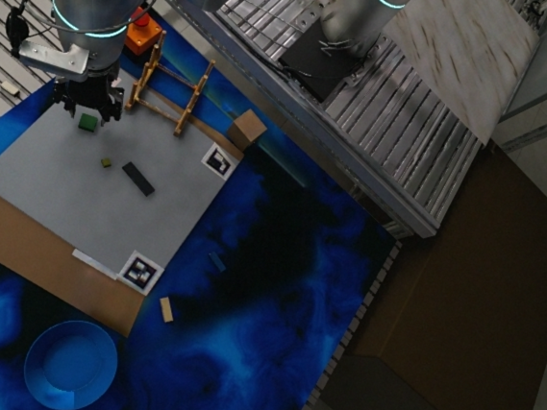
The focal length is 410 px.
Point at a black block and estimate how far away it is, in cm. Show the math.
Position in the image: (132, 168)
Endpoints: (125, 164), (150, 193)
Apparent span = √((150 - 125)² + (193 - 164)²) = 38 px
Actual span ≈ 8.0 cm
Depth = focal length · actual span / apparent span = 410 · 8.0 / 38 = 86.3 cm
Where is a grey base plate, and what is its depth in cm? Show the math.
Position in the image: (119, 235)
Endpoints: (39, 117), (189, 232)
Apparent span = √((189 - 39)² + (232 - 117)²) = 189 px
Actual span ≈ 38.2 cm
Depth = focal length · actual span / apparent span = 410 · 38.2 / 189 = 82.9 cm
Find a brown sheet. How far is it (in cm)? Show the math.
Position in the image: (86, 285)
Endpoints: (33, 283), (60, 237)
Apparent span = √((60 - 33)² + (283 - 237)²) = 53 px
Actual span ≈ 9.7 cm
Depth = focal length · actual span / apparent span = 410 · 9.7 / 53 = 75.0 cm
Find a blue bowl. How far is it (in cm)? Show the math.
Position in the image: (65, 376)
Endpoints: (40, 335), (100, 395)
Apparent span = √((100 - 40)² + (395 - 335)²) = 85 px
Actual span ≈ 14.9 cm
Depth = focal length · actual span / apparent span = 410 · 14.9 / 85 = 71.9 cm
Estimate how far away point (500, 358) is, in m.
1.09
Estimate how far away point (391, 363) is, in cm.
96.0
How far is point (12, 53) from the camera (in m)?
0.54
